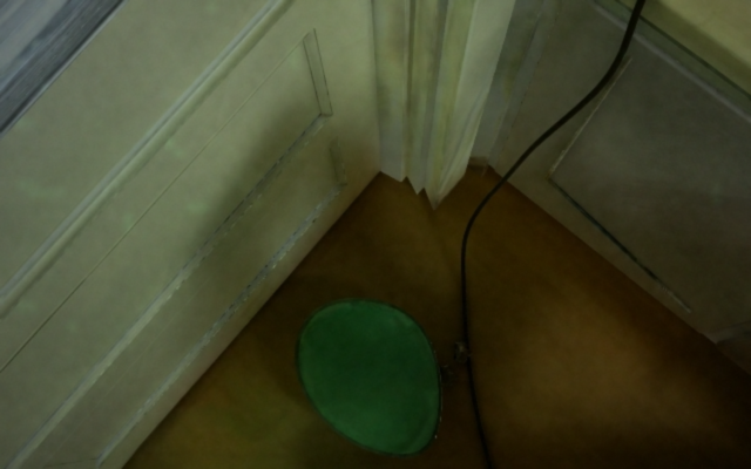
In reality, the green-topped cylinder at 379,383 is 0.23 m wide.
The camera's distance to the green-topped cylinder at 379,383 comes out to 1.45 m.
